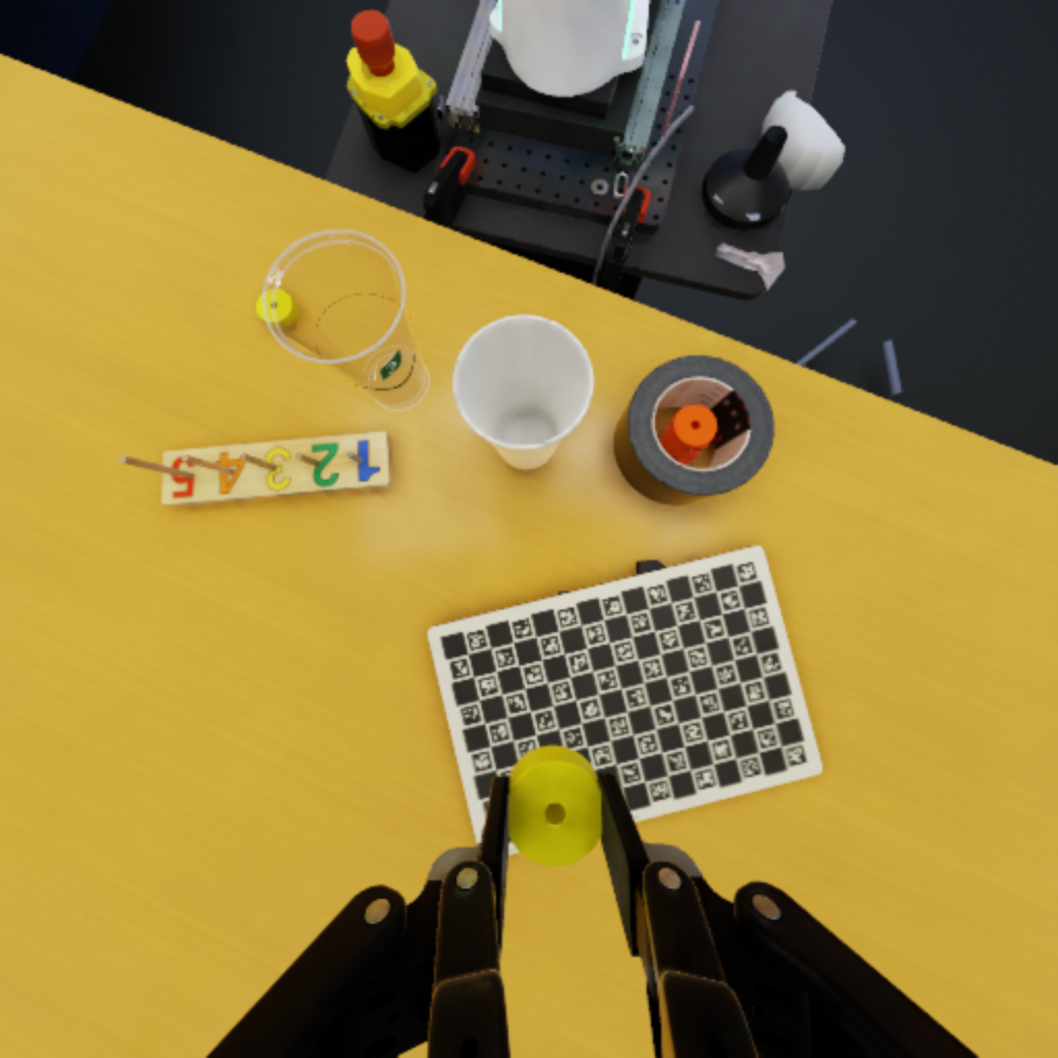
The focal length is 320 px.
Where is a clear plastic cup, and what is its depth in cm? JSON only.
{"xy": [335, 284], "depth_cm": 24.5}
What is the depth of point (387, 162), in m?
0.429
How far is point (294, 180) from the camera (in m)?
0.341
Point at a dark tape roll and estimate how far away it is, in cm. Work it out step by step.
Position in the image: (734, 424)
Edges: (669, 361), (714, 495)
Apparent size = √((714 − 669)² + (495 − 361)²) = 141 px
Real size ≈ 11.5 cm
Distance = focal length × real size ÷ apparent size = 320 × 11.5 ÷ 141 = 26.1 cm
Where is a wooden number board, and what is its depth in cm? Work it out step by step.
Position in the image: (230, 463)
Edges: (163, 479), (392, 458)
Apparent size = √((392 − 163)² + (479 − 458)²) = 230 px
Real size ≈ 21.5 cm
Distance = focal length × real size ÷ apparent size = 320 × 21.5 ÷ 230 = 29.9 cm
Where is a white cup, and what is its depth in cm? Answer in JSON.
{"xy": [521, 364], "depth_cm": 24.5}
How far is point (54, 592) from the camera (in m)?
0.302
